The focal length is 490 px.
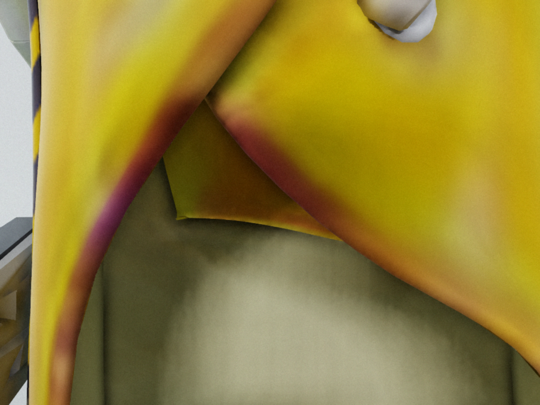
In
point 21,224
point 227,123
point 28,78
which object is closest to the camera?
point 227,123

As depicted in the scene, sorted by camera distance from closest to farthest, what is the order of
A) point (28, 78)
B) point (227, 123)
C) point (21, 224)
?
point (227, 123)
point (21, 224)
point (28, 78)

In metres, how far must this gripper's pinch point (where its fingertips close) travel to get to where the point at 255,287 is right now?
0.006

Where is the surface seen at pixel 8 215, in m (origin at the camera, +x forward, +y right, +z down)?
(0.202, -0.108, 0.006)

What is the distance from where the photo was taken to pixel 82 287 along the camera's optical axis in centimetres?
3.4

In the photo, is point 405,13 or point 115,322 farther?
point 115,322

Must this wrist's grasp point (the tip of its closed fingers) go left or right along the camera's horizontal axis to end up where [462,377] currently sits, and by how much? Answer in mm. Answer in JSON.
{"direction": "right", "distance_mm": 23}

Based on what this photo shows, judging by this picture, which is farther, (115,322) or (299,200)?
(115,322)

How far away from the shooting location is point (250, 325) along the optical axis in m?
0.07

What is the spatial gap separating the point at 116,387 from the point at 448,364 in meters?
0.05

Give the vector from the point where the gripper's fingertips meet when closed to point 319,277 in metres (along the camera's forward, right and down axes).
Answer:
(0.000, 0.003, 0.001)

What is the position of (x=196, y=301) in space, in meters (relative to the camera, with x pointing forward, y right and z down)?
(0.071, -0.011, 0.014)

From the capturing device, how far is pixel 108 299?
0.239ft

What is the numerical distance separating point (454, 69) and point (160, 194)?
4.8 centimetres

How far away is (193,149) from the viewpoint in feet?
0.21

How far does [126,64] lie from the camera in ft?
0.10

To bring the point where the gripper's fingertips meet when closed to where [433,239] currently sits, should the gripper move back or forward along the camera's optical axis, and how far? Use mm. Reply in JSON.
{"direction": "back", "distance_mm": 35}

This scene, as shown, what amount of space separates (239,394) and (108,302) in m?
0.02

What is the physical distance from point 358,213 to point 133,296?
4.9 cm

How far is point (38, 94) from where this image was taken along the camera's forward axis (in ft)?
0.20

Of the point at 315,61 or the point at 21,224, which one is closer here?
the point at 315,61

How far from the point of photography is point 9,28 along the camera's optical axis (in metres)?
0.10

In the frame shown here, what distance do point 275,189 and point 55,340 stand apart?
3.4 cm

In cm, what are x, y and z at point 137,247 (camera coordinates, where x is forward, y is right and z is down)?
(7.3, -2.0, 0.7)

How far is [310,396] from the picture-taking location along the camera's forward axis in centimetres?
6.9

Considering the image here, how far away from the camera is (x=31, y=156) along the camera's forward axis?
20.5 cm

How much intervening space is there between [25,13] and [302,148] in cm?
8.4
